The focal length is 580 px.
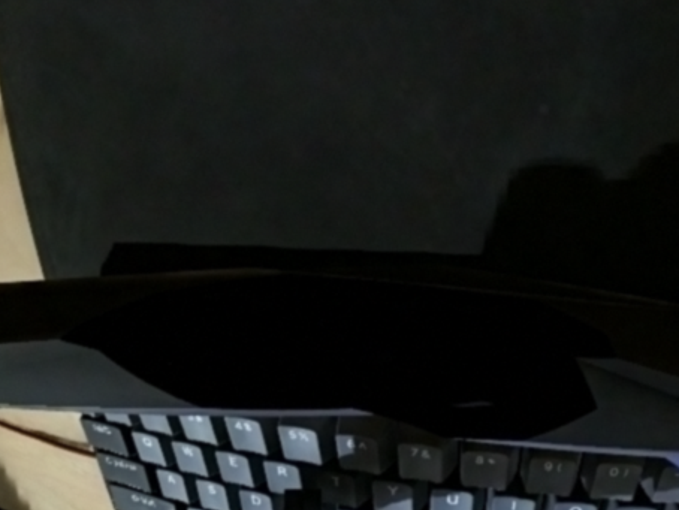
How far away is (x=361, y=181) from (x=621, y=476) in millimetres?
116

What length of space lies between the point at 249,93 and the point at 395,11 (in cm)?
5.4

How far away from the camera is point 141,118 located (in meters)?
0.196

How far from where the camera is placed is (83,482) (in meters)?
0.298

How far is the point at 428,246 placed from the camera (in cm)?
17.7

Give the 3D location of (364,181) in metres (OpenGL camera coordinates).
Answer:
(0.008, 0.022, -0.177)

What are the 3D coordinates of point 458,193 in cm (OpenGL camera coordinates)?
(3.5, 1.8, -16.8)

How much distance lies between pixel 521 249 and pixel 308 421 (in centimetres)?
8.2

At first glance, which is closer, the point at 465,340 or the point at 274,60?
the point at 465,340

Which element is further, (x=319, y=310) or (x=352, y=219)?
(x=352, y=219)

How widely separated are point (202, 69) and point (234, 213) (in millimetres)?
50

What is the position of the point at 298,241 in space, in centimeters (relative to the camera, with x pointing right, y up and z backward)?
(-1.4, 0.4, -19.2)

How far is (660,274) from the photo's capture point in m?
0.154

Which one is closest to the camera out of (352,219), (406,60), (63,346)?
(63,346)

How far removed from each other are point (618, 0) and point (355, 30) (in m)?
0.075

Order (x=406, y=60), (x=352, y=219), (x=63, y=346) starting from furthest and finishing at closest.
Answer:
1. (x=352, y=219)
2. (x=406, y=60)
3. (x=63, y=346)

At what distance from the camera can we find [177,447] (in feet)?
0.646

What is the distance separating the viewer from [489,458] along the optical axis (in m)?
0.151

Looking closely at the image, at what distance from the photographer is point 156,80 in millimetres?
188

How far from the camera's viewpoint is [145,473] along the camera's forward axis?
21.3 cm

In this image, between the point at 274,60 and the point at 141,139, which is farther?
the point at 141,139

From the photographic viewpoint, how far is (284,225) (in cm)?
19.2

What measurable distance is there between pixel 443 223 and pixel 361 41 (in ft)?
0.195
